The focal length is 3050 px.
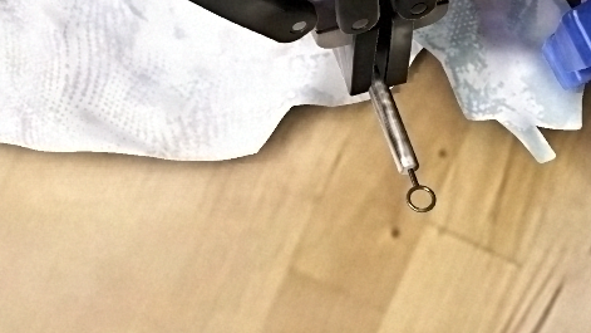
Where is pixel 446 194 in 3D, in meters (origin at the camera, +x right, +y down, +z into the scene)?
(0.047, 0.009, 0.956)

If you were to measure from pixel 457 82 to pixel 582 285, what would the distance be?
0.08m

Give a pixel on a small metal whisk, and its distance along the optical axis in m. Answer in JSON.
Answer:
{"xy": [394, 136], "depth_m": 0.884}

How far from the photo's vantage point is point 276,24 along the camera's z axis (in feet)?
2.76

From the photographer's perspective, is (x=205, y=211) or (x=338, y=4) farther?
(x=205, y=211)

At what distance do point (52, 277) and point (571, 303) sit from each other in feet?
0.53

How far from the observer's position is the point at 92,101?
0.93 meters

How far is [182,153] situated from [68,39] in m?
0.05

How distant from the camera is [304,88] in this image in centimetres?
93.8

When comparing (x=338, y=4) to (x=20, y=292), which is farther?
(x=20, y=292)

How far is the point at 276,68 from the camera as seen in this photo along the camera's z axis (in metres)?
0.94

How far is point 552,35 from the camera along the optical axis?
92.9cm

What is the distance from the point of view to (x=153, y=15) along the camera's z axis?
94.6 cm

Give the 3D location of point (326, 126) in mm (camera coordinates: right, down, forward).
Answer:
(10, -13, 954)

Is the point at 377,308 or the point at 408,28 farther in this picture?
the point at 377,308

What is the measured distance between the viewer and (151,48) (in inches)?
37.21

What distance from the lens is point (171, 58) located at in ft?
3.10

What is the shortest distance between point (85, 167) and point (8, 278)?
42 millimetres
